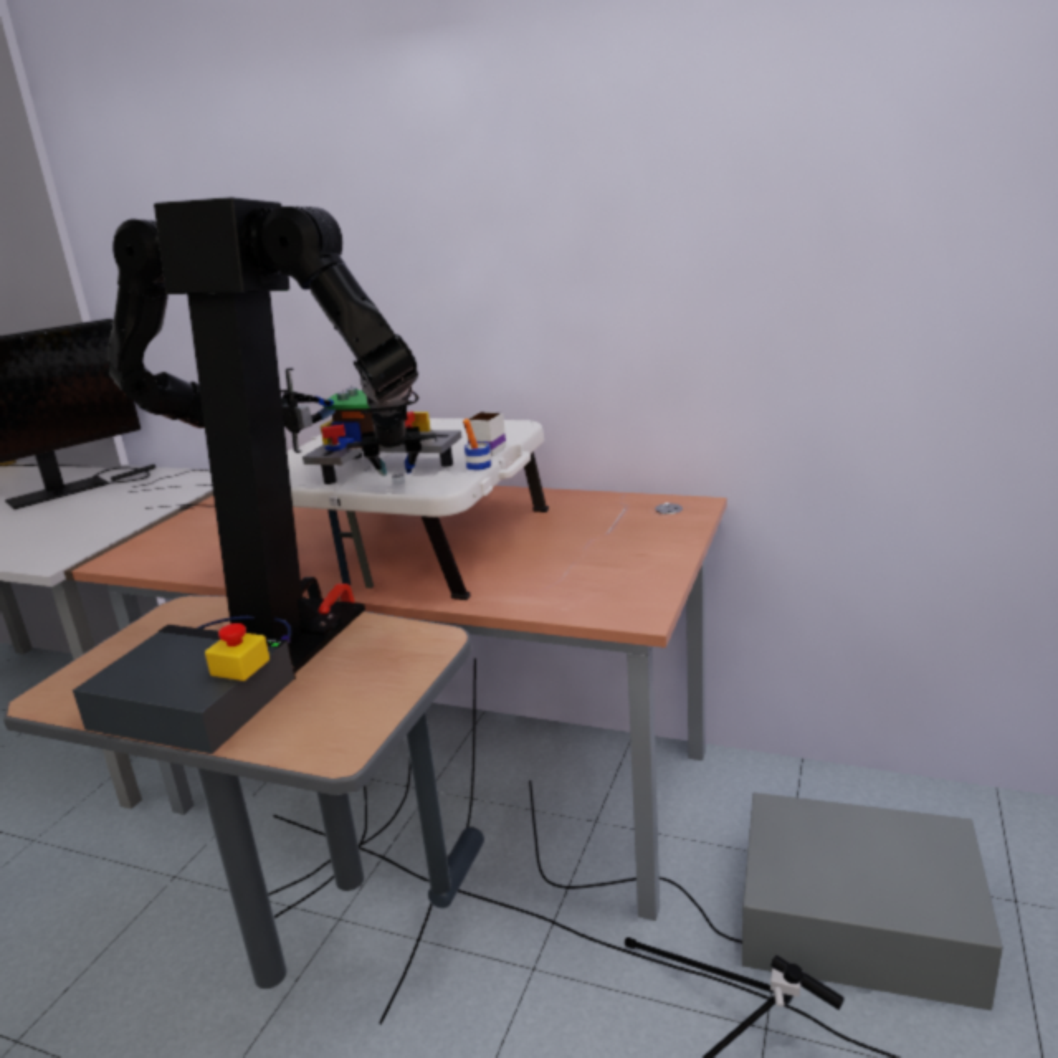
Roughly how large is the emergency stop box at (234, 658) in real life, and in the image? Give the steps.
Actual size ~ 7.5 cm
Edges: (223, 677), (251, 634)
Apparent size = sqrt((251 - 223)**2 + (677 - 634)**2) = 51 px
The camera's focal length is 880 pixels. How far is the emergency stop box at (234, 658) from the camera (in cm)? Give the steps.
Depth = focal length * actual size / apparent size = 880 * 7.5 / 51 = 129.4 cm
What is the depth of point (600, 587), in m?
1.726
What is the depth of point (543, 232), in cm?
203.2
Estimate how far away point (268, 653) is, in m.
1.360
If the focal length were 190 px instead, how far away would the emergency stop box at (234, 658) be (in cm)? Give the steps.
Depth = focal length * actual size / apparent size = 190 * 7.5 / 51 = 27.9 cm
